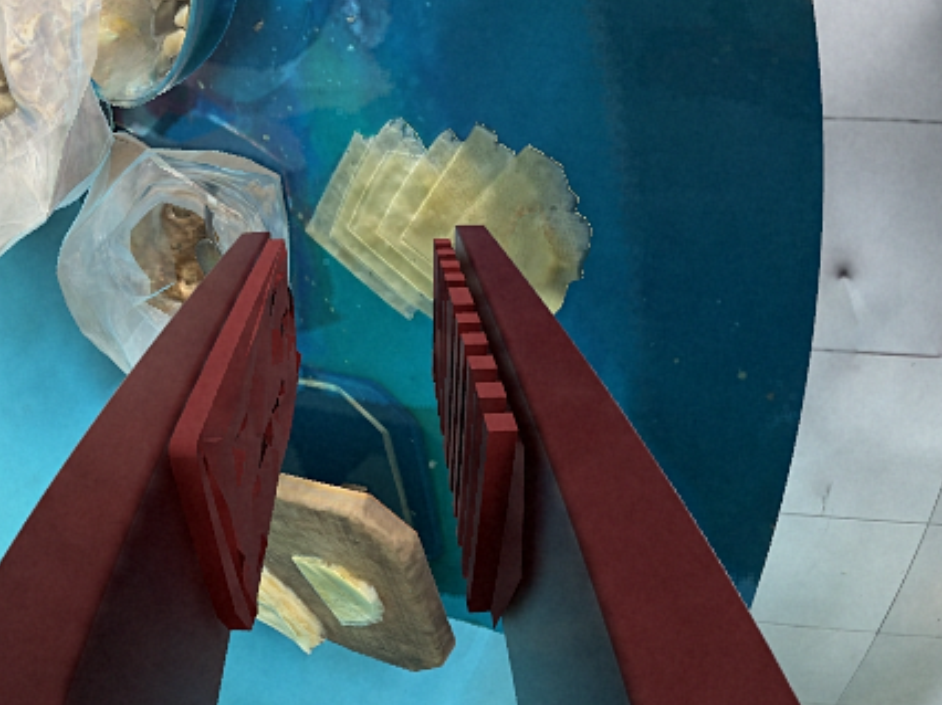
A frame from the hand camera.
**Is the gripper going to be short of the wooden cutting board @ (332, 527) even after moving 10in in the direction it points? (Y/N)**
N.

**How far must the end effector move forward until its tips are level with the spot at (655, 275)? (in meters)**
0.134m.

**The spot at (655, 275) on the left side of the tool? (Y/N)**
N.

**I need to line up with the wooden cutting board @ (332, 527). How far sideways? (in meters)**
Left 0.027m.

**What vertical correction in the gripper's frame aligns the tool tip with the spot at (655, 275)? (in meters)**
Down 0.046m.

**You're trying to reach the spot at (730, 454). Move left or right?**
Right.

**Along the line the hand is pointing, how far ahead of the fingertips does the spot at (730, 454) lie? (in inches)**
4.4in.

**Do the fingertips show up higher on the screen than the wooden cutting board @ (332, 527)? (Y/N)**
Y.

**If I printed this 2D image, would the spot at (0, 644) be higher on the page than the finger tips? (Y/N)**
N.

